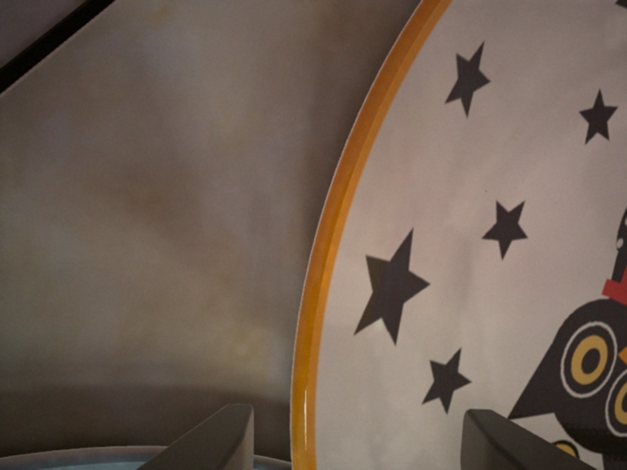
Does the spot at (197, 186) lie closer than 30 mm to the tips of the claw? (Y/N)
N
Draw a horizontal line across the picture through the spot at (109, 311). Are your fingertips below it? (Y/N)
Y
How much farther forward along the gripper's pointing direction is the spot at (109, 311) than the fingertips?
16 mm
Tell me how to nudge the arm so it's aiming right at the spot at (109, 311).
left: 44 mm and up: 16 mm
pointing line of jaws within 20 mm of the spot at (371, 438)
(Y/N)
Y
